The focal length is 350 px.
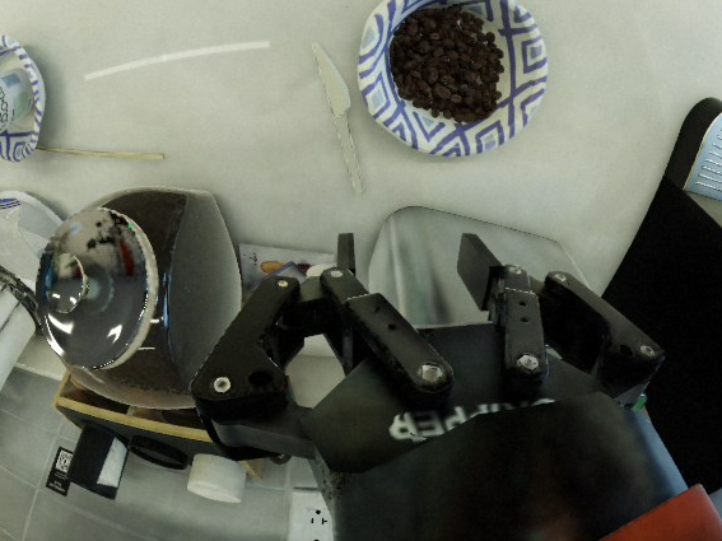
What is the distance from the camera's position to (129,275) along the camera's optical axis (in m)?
0.215

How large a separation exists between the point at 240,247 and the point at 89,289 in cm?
18.6

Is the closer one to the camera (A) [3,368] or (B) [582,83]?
(B) [582,83]

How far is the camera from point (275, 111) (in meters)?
0.284

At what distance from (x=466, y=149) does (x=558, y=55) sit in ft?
0.433

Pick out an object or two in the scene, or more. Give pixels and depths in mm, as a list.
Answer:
- silver jar lid [87, 293]: 208 mm
- black container [89, 465]: 276 mm
- pale utensil [336, 105]: 279 mm
- snack packet [255, 270]: 402 mm
- black round lid [153, 447]: 307 mm
- paper bowl [483, 134]: 269 mm

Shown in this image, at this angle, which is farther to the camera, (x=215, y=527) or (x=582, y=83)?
(x=215, y=527)

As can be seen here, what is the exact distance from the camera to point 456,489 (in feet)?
0.127

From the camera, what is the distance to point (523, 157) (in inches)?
12.23

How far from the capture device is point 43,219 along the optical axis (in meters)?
0.347

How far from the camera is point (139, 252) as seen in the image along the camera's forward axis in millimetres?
218

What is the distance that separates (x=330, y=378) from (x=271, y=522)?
8.77 inches

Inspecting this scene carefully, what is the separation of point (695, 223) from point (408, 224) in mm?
330

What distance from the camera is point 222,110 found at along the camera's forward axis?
0.280 m

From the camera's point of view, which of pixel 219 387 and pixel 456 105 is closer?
pixel 219 387

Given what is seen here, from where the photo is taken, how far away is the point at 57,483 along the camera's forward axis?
1.051 feet

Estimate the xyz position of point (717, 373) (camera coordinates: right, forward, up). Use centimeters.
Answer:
(36.3, 21.6, -10.7)

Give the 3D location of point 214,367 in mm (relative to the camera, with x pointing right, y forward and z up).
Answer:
(-36, 81, -24)
